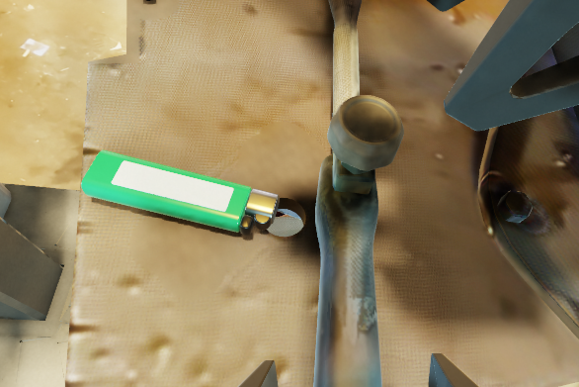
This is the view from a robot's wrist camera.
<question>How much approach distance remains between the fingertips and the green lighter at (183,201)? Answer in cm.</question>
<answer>That'd be 7.3 centimeters.</answer>
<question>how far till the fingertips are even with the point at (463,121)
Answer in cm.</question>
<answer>I'd say 2.1 centimeters.</answer>
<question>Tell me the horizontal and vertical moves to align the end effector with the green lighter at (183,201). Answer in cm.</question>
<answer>Correction is 7.3 centimeters to the left and 2.7 centimeters up.</answer>
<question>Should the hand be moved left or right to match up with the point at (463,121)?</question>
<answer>Easy: right.</answer>
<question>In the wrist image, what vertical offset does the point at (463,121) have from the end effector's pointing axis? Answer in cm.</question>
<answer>Estimate: 6.8 centimeters up.</answer>
